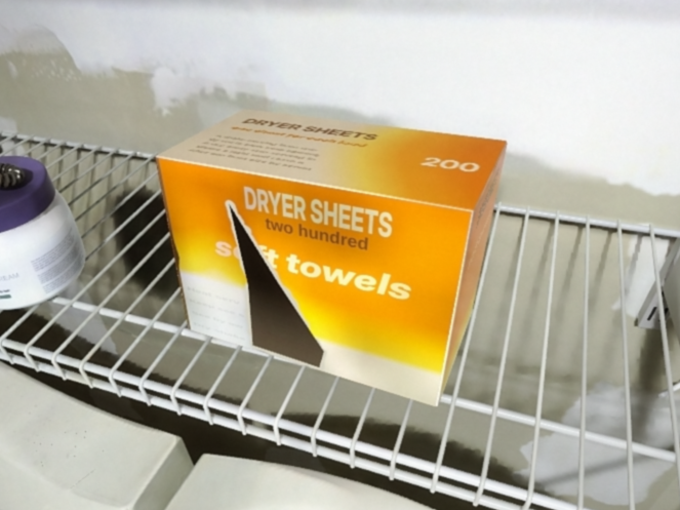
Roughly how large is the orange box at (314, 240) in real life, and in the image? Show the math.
Physical size ≈ 18.5 cm
Endpoints: (165, 209), (479, 275)
Apparent size = sqrt((479 - 165)^2 + (275 - 209)^2) = 321 px
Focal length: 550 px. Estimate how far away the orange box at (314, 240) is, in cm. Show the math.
Depth = focal length * physical size / apparent size = 550 * 18.5 / 321 = 31.7 cm
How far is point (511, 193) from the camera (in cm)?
53.4
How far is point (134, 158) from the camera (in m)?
0.676
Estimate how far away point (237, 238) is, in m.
0.313
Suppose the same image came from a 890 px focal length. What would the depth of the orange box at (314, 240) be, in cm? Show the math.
Depth = focal length * physical size / apparent size = 890 * 18.5 / 321 = 51.3 cm
